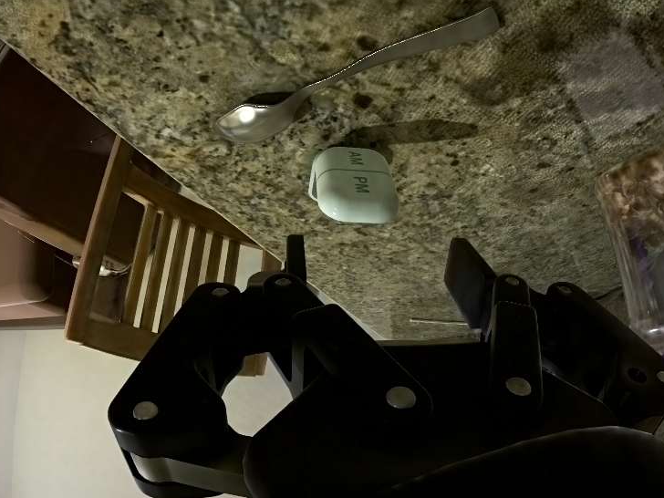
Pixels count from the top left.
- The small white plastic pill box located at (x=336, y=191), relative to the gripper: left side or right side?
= left
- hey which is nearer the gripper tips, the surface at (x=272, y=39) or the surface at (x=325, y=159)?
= surface at (x=325, y=159)
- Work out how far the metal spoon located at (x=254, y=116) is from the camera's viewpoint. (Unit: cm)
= 21.3
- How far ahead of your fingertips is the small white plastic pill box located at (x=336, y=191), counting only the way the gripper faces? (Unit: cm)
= 4.4
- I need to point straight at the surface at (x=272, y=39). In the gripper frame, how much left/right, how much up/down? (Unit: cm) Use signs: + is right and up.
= -4.6, 9.0
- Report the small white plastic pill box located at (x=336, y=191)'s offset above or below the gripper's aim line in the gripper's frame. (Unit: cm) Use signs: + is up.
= 1.4
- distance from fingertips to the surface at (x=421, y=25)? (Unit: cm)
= 11.0
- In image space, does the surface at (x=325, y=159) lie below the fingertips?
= no
